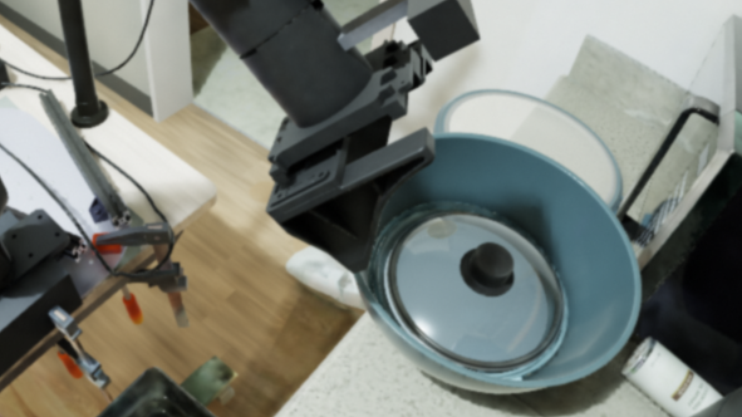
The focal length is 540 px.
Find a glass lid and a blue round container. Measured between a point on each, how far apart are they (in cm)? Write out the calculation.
Glass lid: pixel (489, 271), depth ≈ 49.7 cm
Blue round container: pixel (404, 220), depth ≈ 57.9 cm
Gap across the image ≈ 8.7 cm
Depth gap = 57.9 − 49.7 = 8.2 cm
Total distance = √(gap across the image² + depth gap²) = √(8.7² + 8.2²) = 12.0 cm
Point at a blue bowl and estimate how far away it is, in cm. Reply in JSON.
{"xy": [588, 232], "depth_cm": 55.2}
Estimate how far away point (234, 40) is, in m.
0.272
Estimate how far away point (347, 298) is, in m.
1.450
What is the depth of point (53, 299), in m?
0.532
